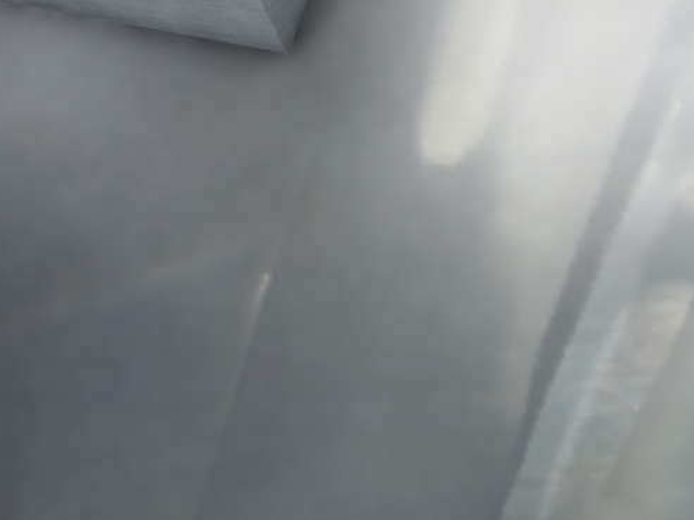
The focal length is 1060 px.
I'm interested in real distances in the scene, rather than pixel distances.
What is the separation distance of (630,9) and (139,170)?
16.8cm

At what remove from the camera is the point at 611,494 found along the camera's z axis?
29.1cm

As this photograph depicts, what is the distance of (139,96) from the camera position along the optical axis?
35.9 cm

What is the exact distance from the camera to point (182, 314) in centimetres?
33.2

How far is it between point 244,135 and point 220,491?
0.373ft

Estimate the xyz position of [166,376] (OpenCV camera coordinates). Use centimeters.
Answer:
(-5.6, 3.6, 32.7)

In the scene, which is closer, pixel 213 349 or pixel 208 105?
pixel 213 349

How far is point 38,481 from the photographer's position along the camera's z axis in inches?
12.78

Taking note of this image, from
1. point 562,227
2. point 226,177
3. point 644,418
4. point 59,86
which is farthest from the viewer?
point 59,86

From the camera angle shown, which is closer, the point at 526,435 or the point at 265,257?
the point at 526,435

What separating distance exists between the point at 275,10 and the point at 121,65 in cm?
6.6

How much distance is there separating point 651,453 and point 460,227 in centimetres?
8.4

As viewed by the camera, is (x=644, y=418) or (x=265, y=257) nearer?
(x=644, y=418)

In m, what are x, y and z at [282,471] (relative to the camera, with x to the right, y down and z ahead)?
(-0.019, 0.061, 0.311)

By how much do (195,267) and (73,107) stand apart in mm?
78

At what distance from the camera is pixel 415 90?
13.34 inches

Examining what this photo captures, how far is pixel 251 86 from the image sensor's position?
35.1 centimetres

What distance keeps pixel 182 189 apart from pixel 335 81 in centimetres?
6.2

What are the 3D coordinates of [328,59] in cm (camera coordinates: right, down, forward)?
(-0.6, -6.7, 34.9)

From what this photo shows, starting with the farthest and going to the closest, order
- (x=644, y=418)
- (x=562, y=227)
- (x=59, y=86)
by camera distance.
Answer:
(x=59, y=86)
(x=562, y=227)
(x=644, y=418)

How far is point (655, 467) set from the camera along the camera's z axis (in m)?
0.291

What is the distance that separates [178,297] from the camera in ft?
1.094

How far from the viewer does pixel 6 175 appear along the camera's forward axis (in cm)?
36.0
